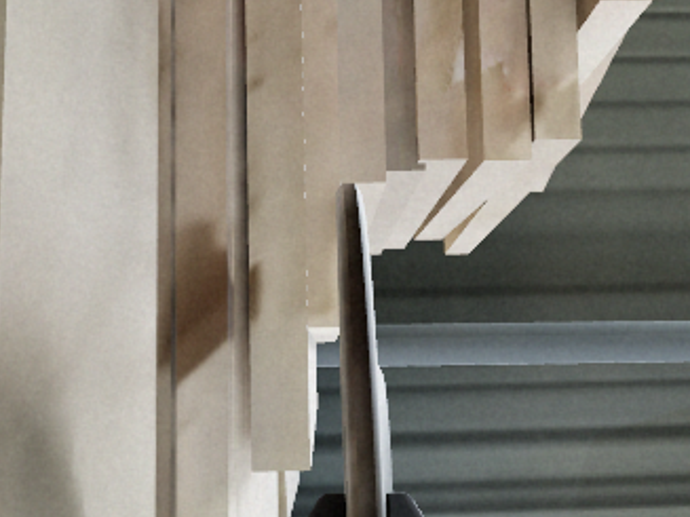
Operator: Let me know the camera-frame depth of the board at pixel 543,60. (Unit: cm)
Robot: About 32.8cm
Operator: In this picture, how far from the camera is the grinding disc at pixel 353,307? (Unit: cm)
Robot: About 10.4cm
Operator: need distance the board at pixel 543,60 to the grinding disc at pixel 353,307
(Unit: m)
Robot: About 0.252m
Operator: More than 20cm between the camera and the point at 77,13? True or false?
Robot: False
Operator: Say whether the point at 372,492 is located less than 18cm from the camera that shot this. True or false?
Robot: True
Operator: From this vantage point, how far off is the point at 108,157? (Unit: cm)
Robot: About 18.3cm
